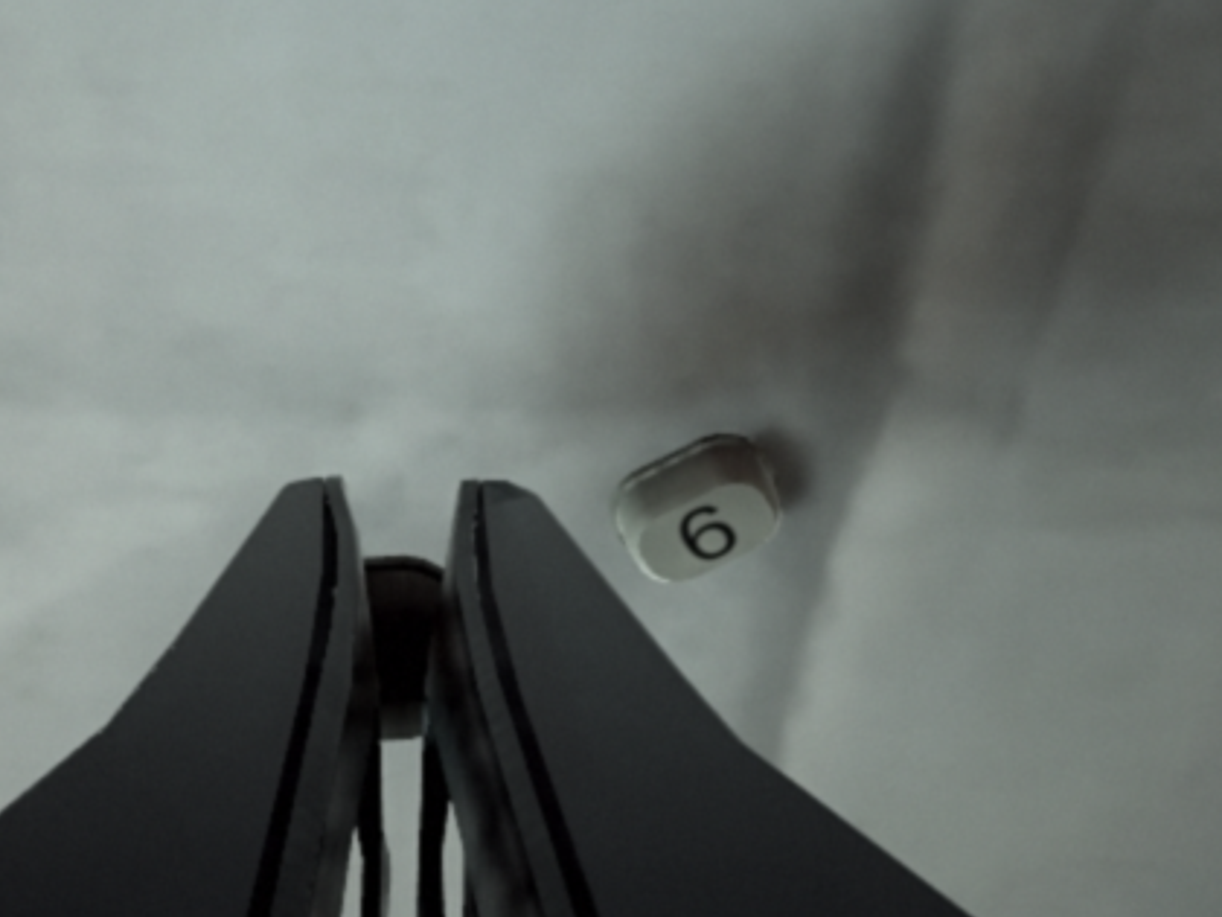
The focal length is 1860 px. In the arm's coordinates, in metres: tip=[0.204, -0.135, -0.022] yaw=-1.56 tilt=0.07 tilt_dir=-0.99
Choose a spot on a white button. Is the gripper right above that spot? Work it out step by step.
White button: at (653, 516)
Spot straight below the gripper: (369, 382)
Error right in the image ≈ 0.019 m
Error up in the image ≈ -0.008 m
Image right, in the arm's axes = (cos(yaw), sin(yaw)) = (cos(-1.56), sin(-1.56)) = (0.011, -1.000)
Image up, in the arm's axes = (-sin(yaw), cos(yaw)) = (1.000, 0.011)
Move = error right × image right + error up × image up = 0.019 × (0.011, -1.000) + (-0.008) × (1.000, 0.011) = (-0.008, -0.019) m
Target = tip + move = (0.204, -0.135) + (-0.008, -0.019) = (0.196, -0.154) m
Distance to move = √((-0.008)² + (-0.019)²) = 0.021 m
Lined up (within 0.02 m)? 0.021 ≥ 0.02, so no
